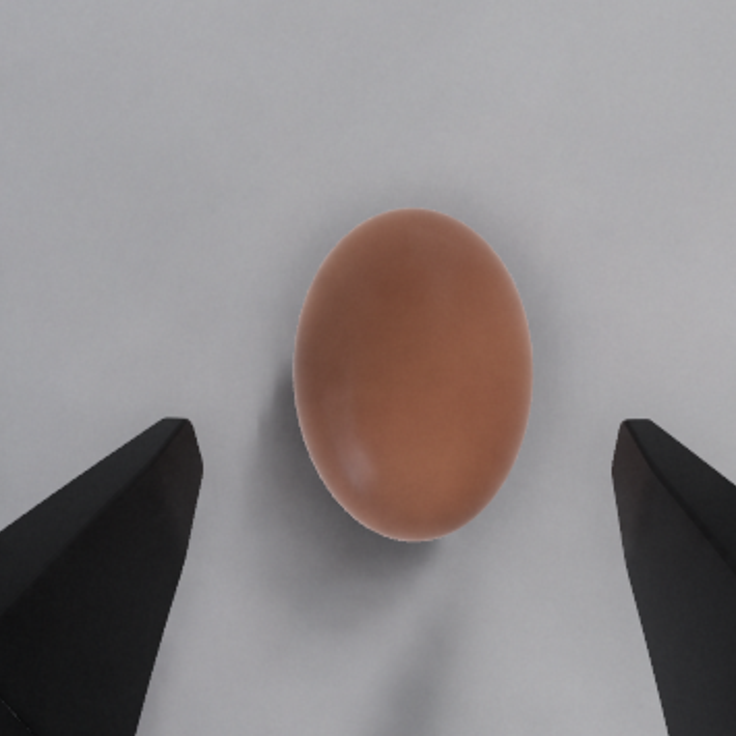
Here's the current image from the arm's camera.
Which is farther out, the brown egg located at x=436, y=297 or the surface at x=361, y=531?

surface at x=361, y=531

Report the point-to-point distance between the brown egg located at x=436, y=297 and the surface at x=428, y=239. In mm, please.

11

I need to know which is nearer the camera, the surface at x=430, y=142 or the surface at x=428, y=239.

surface at x=428, y=239

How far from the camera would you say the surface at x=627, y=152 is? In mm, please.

130

